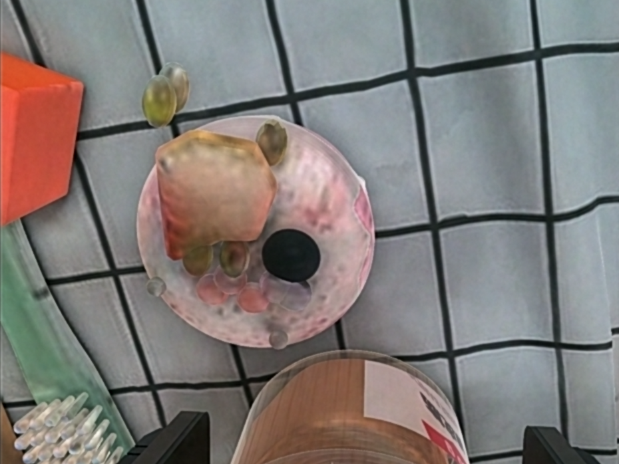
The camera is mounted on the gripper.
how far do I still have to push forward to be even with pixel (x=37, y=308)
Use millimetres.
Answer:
34 mm
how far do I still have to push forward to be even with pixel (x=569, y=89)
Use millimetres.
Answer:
18 mm
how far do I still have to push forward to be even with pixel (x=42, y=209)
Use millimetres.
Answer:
33 mm
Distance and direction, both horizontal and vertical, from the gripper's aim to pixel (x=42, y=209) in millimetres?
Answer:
112 mm left; 66 mm up
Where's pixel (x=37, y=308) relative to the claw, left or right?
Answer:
Left
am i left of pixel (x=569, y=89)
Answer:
Yes
